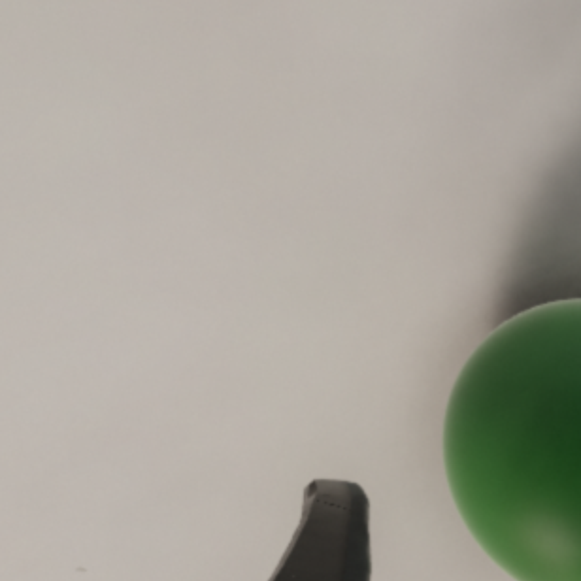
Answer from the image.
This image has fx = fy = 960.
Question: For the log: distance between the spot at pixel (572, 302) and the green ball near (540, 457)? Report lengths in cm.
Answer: 2.6 centimeters

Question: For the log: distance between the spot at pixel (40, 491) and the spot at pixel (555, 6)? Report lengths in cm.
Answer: 12.7 centimeters

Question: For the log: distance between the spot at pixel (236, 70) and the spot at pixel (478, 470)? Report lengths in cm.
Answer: 7.2 centimeters

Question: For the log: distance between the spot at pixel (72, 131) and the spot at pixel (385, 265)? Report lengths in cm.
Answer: 5.8 centimeters

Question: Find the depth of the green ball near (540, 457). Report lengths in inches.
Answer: 5.1 inches

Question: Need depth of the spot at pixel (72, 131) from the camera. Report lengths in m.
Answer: 0.161 meters

